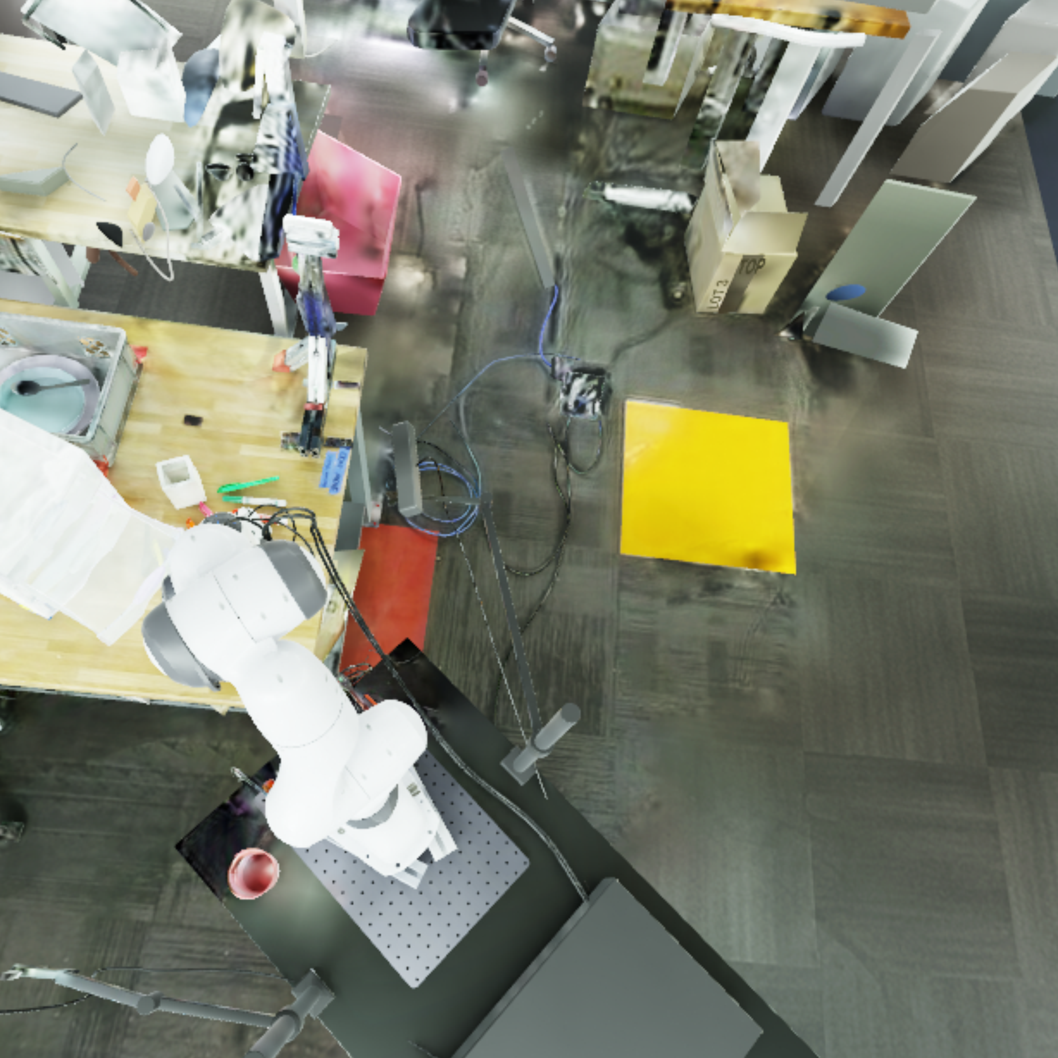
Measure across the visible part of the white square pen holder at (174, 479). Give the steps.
Real span ≈ 10.9 cm
Edge pixels: (173, 458), (188, 506)
Span in pixels = sqrt((188 - 173)^2 + (506 - 458)^2) = 50 px
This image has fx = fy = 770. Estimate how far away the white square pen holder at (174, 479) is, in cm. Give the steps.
Distance = focal length * real span / span in pixels = 770 * 10.9 / 50 = 167.9 cm
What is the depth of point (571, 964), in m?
1.36
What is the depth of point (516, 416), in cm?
277.4
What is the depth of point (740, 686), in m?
2.49
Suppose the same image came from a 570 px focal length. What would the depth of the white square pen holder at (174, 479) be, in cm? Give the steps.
Distance = focal length * real span / span in pixels = 570 * 10.9 / 50 = 124.3 cm
